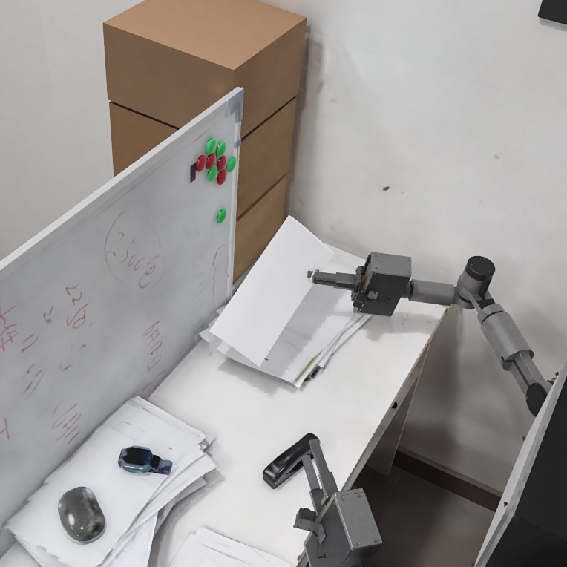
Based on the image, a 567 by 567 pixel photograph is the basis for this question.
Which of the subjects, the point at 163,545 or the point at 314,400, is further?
the point at 314,400

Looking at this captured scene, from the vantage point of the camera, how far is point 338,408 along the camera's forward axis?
4.727ft

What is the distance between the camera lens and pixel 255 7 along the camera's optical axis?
1474 millimetres

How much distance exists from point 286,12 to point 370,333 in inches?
26.16

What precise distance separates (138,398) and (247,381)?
0.713ft

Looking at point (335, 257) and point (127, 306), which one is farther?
point (335, 257)

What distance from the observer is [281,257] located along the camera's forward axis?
1455mm

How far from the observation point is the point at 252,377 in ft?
4.851

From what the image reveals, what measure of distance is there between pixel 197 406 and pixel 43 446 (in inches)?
12.96

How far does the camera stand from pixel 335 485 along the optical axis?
1.063 meters

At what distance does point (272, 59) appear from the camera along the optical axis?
55.21 inches

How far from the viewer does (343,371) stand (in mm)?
1510

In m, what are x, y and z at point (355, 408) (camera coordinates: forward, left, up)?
(1.444, -0.136, -0.238)

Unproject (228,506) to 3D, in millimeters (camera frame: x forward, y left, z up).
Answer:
(1270, 91, -373)

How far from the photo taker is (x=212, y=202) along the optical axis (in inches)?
53.04

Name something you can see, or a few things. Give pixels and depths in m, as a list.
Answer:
- dark grey computer mouse (86, 526): 1.136 m

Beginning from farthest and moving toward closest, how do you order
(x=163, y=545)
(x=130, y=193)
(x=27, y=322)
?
1. (x=163, y=545)
2. (x=130, y=193)
3. (x=27, y=322)

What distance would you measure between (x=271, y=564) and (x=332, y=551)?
21.9 cm
